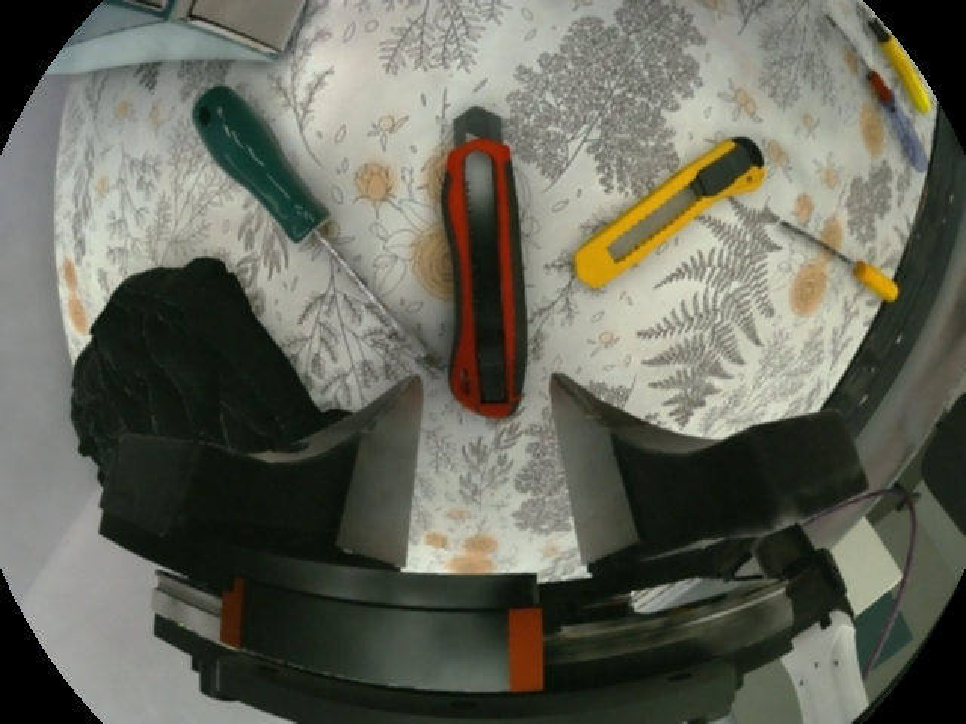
Looking down the gripper's axis, how far ahead of the tips is the long green screwdriver at (x=255, y=165)?
[A] 13 centimeters
[B] 6 centimeters
[C] 47 centimeters
[D] 24 centimeters
B

Along the tool's pointing axis, how far past the tip is the yellow-orange screwdriver at (x=868, y=273)?
[A] 10 centimeters
[B] 5 centimeters
[C] 3 centimeters
B

whats the distance to the surface at (x=595, y=6) from the gripper fingers
[A] 11 centimeters
[B] 51 centimeters
[C] 31 centimeters
[D] 18 centimeters
D

